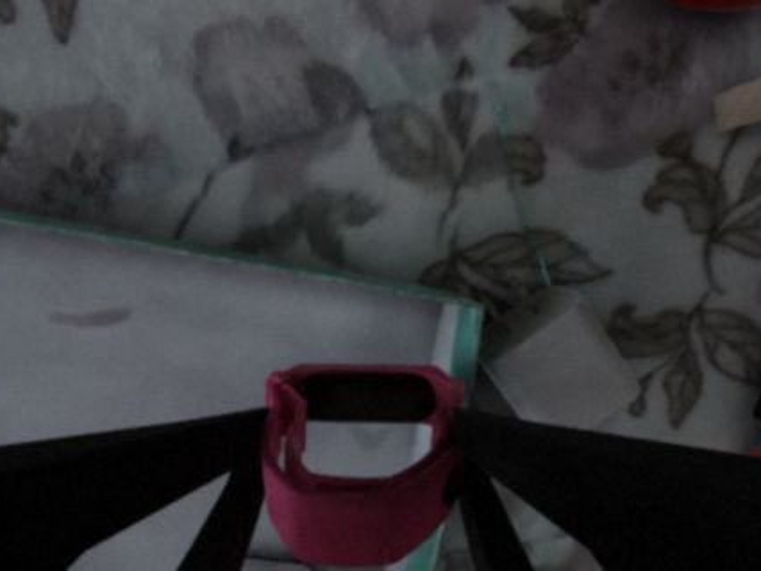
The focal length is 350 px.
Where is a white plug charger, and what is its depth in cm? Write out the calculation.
Position in the image: (551, 329)
Edge pixels: (498, 387), (598, 321)
Size in the image = √((598 - 498)² + (387 - 321)²) = 120 px
True size ≈ 4.1 cm
Distance from the camera = focal length · true size / size in the image = 350 · 4.1 / 120 = 12.0 cm
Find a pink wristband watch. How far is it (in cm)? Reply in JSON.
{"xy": [320, 527], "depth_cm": 6.1}
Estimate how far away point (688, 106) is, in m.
0.13
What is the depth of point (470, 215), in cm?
14.0
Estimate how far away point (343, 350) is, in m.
0.14
